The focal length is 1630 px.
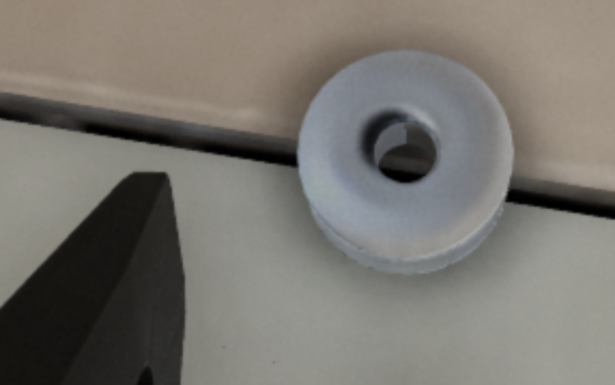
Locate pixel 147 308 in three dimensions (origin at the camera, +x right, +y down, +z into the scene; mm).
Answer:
(-11, 8, 114)

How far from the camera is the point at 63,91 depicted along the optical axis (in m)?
0.172

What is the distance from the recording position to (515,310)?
0.162 metres

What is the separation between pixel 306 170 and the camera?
157mm

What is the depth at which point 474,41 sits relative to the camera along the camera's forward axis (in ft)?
0.559

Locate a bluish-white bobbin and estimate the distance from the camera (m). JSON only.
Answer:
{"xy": [469, 192], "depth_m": 0.155}

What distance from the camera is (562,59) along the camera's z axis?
16.9cm

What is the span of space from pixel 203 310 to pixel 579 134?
4.3 cm

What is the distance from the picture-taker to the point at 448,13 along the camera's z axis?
6.74 inches

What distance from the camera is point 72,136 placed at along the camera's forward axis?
16.9 centimetres

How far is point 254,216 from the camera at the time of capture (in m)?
0.166

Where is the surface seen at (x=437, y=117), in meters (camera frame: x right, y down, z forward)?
(0.013, -0.007, 0.157)

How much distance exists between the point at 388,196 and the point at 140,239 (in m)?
0.048
